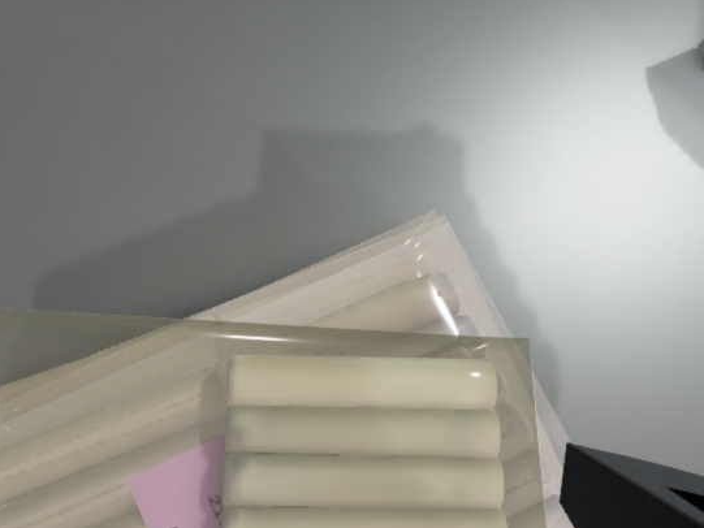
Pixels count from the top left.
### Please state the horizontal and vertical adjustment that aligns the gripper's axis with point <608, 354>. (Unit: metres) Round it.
0.12 metres right, then 0.04 metres down

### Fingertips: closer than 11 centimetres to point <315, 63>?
No

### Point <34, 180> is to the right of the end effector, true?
No

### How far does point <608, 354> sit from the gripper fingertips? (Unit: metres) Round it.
Approximately 0.21 metres

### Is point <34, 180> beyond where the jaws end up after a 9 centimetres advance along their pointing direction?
Yes

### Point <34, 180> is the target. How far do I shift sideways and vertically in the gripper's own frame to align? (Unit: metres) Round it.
0.09 metres left, then 0.02 metres up

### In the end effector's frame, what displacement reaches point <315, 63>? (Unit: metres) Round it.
0.02 metres right, then 0.06 metres up, then 0.21 metres forward

